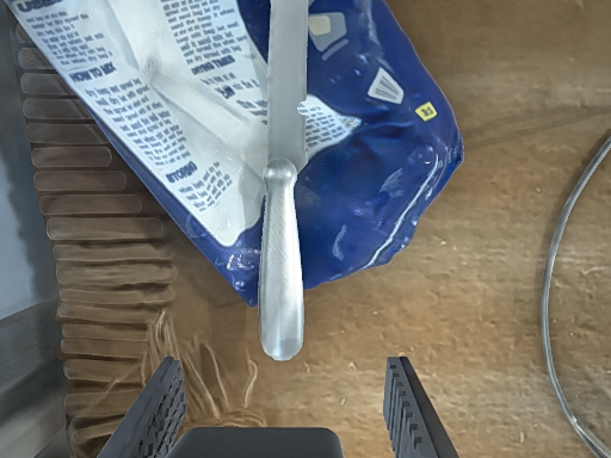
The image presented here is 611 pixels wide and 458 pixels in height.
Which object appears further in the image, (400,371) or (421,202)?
(421,202)

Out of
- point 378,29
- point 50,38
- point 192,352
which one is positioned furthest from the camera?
point 192,352

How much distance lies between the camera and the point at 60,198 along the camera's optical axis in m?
0.210

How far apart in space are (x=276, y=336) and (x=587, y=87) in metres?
0.242

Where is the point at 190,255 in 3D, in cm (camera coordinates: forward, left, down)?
(22.1, 7.2, 1.7)

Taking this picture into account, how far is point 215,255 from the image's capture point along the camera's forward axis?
0.185 meters

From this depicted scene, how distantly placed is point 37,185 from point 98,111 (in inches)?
3.38

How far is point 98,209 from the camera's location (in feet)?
0.686

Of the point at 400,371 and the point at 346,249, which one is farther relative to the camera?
the point at 346,249

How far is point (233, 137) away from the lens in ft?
0.628

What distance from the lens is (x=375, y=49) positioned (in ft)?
0.619

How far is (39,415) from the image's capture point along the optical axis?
237 millimetres

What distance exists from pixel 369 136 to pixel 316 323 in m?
0.126

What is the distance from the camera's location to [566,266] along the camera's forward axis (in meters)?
0.233

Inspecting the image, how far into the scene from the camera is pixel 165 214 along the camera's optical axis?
0.215 m

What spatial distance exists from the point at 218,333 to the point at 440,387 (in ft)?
0.502

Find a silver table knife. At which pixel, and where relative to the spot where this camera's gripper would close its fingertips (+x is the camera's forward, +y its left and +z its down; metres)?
(282,70), offset (0.051, 0.005, -0.134)

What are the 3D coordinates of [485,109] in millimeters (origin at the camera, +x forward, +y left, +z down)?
(223, -113, -75)
